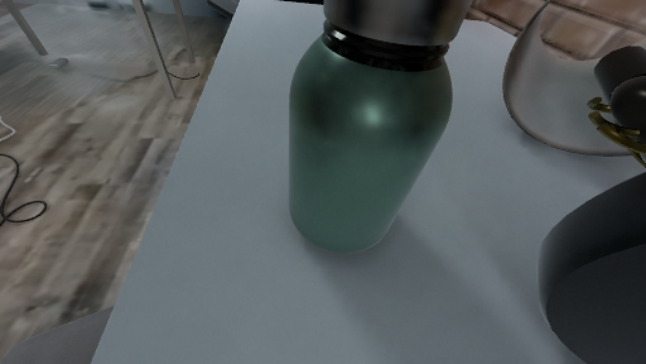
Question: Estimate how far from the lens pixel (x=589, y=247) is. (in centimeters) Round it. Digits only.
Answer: 8

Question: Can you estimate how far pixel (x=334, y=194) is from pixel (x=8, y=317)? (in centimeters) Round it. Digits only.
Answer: 119

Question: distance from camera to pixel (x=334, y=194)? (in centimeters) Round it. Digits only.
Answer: 10

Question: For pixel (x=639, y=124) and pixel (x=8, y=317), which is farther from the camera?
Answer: pixel (x=8, y=317)

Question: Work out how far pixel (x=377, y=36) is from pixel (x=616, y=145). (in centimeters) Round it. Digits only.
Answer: 31

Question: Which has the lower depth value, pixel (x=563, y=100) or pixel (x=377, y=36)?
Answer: pixel (x=377, y=36)

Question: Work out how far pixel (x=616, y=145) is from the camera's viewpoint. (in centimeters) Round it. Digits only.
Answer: 23

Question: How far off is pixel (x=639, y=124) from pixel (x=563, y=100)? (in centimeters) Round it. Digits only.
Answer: 15

